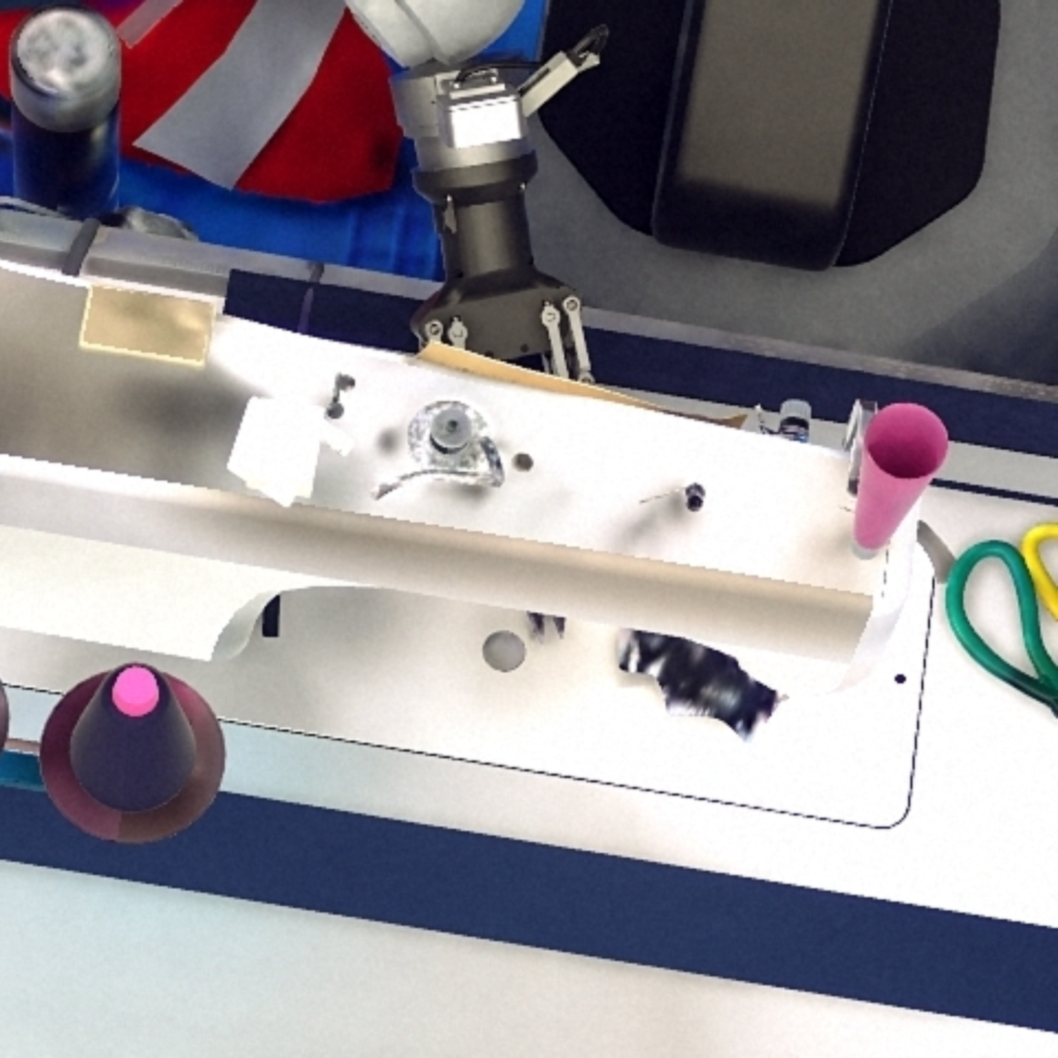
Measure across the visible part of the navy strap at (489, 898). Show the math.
Actual size ≈ 5.8 cm
Edges: (483, 938), (500, 835)
Size in pixels = sqrt((500 - 483)^2 + (938 - 835)^2) = 104 px
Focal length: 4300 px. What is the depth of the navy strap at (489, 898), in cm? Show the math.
Depth = focal length * actual size / size in pixels = 4300 * 5.8 / 104 = 239.8 cm
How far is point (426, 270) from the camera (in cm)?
269.6
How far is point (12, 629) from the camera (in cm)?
235.2
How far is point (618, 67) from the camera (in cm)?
298.0
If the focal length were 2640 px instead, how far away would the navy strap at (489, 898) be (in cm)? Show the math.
Depth = focal length * actual size / size in pixels = 2640 * 5.8 / 104 = 147.2 cm
